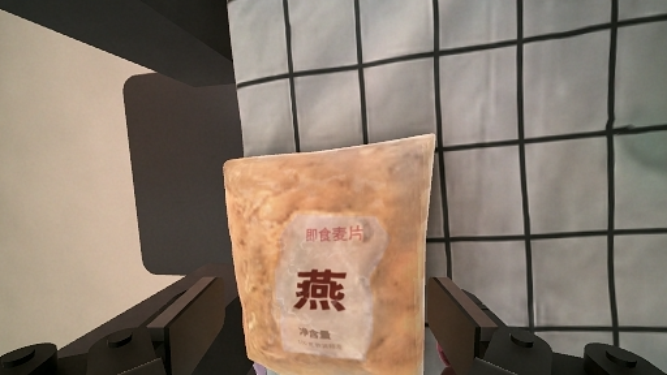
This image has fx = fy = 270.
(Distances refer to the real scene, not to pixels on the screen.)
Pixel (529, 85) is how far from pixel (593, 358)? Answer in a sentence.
The real-world distance between pixel (593, 358) and pixel (529, 85) is approximately 0.120 m.
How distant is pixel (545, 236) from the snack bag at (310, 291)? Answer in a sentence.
The snack bag at (310, 291) and pixel (545, 236) sit about 0.120 m from each other.
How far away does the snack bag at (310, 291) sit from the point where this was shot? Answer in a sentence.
From the look of it, the snack bag at (310, 291) is 0.129 m from the camera.
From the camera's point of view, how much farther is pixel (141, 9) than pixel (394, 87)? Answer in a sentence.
Pixel (141, 9) is more remote from the camera than pixel (394, 87) by 0.131 m.
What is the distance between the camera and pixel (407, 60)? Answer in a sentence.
From the look of it, pixel (407, 60) is 0.140 m from the camera.
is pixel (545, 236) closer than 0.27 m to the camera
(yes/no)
Yes.
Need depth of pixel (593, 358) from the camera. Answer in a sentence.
Measured from the camera, pixel (593, 358) is 0.062 m away.
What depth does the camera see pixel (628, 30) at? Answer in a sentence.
In this image, the depth of pixel (628, 30) is roughly 0.123 m.
